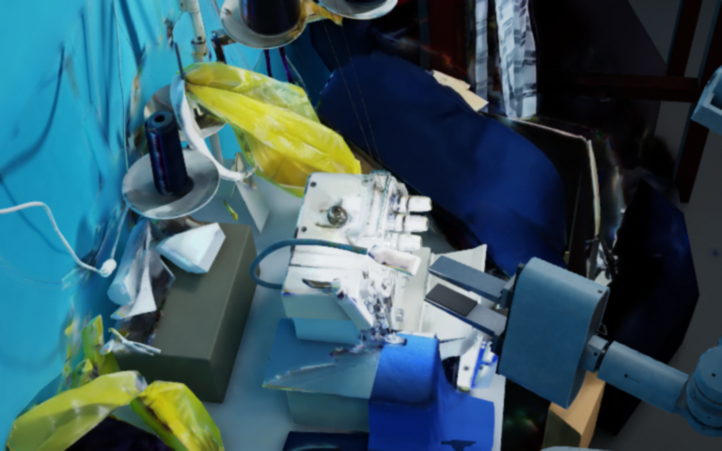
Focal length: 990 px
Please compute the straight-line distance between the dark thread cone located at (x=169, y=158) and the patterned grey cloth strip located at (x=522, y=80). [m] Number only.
1.06
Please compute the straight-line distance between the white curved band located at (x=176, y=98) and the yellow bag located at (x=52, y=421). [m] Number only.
0.43
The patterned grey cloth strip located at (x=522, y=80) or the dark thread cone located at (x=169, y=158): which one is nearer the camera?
dark thread cone
